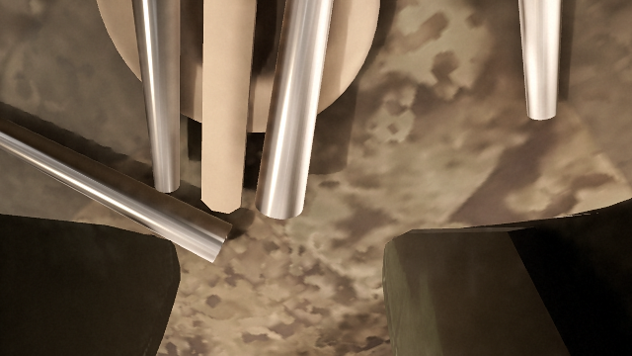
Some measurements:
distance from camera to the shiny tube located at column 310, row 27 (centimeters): 13.9
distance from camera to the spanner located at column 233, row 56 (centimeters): 15.8
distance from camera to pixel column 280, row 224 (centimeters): 21.7
